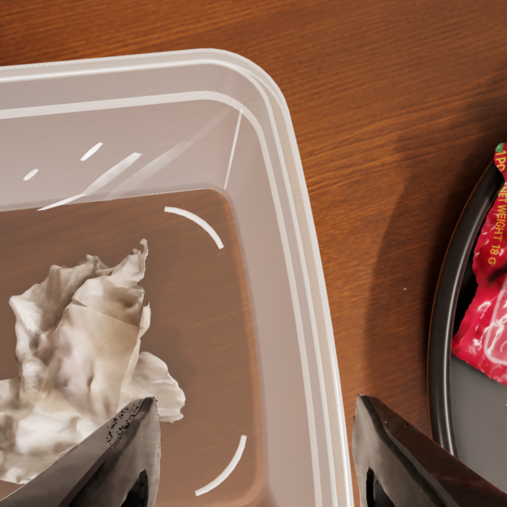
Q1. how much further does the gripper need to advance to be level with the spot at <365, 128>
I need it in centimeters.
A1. 16.4 centimeters

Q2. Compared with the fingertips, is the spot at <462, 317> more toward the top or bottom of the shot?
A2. Top

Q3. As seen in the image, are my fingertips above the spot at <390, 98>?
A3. Nope

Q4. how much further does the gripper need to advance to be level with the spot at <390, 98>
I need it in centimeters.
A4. 17.2 centimeters

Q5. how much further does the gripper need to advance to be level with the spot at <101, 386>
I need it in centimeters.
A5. 7.3 centimeters

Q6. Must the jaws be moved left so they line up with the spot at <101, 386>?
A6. Yep

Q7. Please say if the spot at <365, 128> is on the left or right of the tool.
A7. Right

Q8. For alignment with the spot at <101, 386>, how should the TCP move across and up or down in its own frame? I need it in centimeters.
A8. 6.3 centimeters left, 4.7 centimeters down

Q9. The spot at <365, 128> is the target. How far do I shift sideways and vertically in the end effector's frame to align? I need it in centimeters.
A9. 6.0 centimeters right, 4.9 centimeters up

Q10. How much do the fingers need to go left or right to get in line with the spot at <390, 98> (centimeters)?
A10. 7.4 centimeters right

